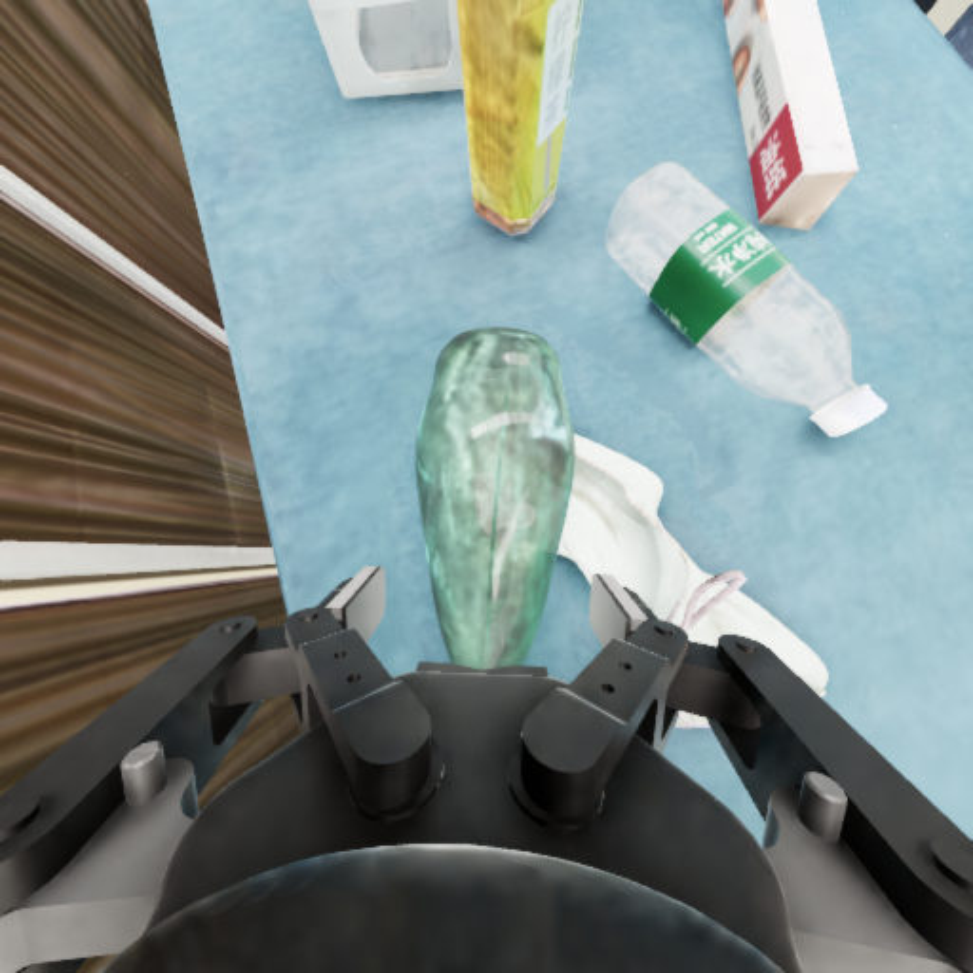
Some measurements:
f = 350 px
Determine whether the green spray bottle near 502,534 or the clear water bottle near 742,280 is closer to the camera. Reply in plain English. I'd say the green spray bottle.
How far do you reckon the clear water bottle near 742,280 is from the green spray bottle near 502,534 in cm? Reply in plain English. Close to 22.9 centimetres.
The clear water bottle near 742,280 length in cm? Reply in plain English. Best guess, 20.7 centimetres.
